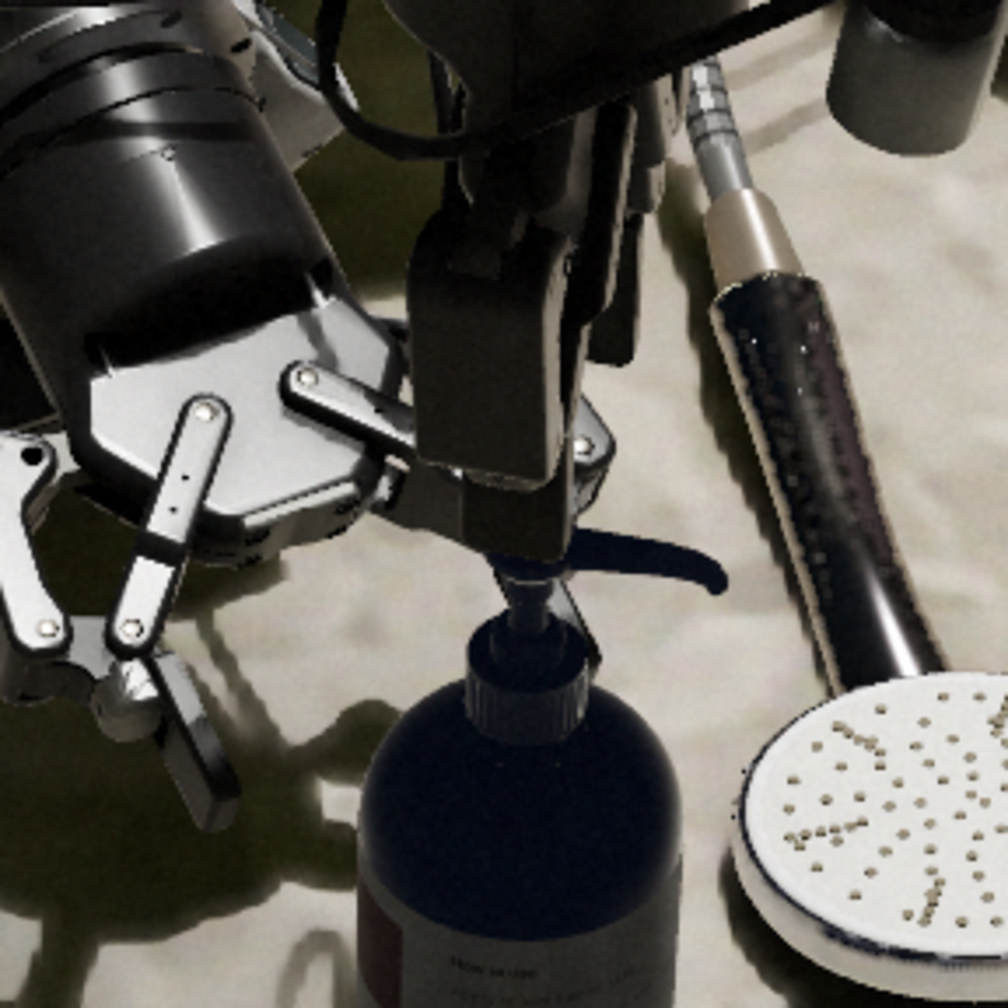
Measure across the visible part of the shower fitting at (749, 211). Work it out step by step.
True span ≈ 2.0 cm
Endpoints: (704, 221), (776, 206)
Span in the image = sqrt((776 - 704)^2 + (221 - 206)^2) = 74 px
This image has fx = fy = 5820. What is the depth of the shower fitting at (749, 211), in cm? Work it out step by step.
Distance from the camera = focal length * true span / span in the image = 5820 * 2.0 / 74 = 157.3 cm
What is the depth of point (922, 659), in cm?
147.7
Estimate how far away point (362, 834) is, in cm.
126.9
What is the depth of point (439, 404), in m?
1.123
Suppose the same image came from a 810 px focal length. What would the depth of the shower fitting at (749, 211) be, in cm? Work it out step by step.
Distance from the camera = focal length * true span / span in the image = 810 * 2.0 / 74 = 21.9 cm
